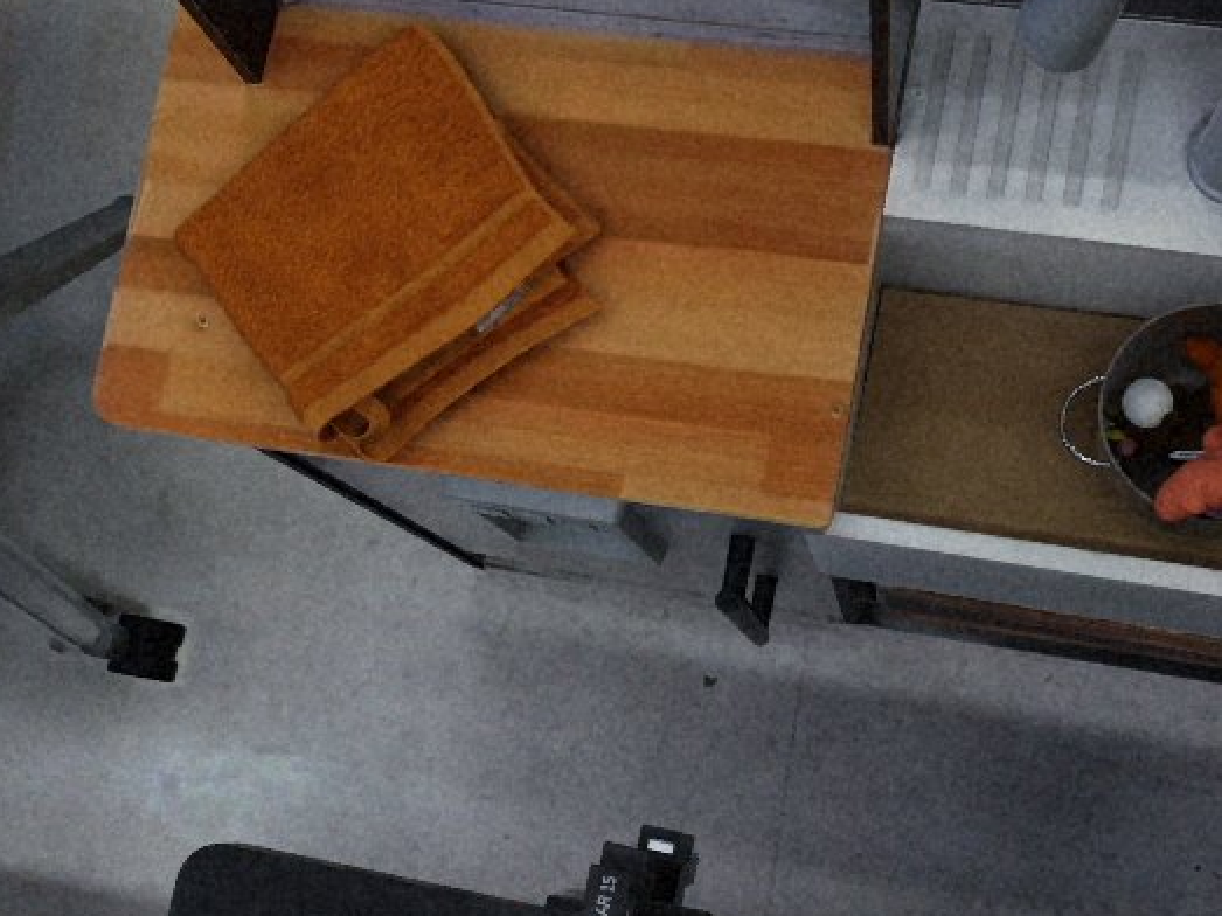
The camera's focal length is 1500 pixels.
depth at the orange towel @ (396, 223): 76.2cm
the orange towel @ (396, 223) breadth: 17.4cm
